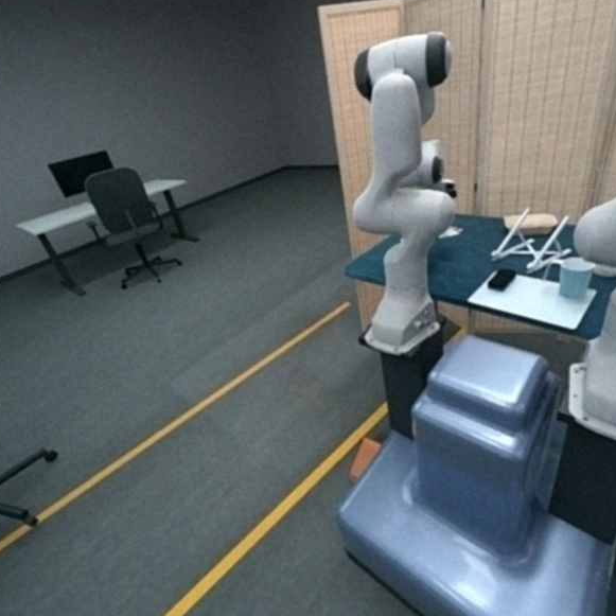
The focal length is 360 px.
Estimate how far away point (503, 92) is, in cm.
149.0
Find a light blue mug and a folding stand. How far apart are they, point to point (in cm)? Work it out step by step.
Light blue mug: at (582, 273), depth ~ 98.7 cm
Folding stand: at (499, 254), depth ~ 132.4 cm
Difference in the image plane ~ 10.5 cm
Depth difference = 132.4 - 98.7 = 33.7 cm
Total distance = sqrt(difference in the image plane**2 + depth difference**2) = sqrt(10.5**2 + 33.7**2) = 35.3 cm
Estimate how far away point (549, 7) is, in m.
1.325
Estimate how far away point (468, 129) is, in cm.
163.1
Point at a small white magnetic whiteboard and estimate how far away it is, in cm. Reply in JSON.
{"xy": [541, 304], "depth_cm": 104.7}
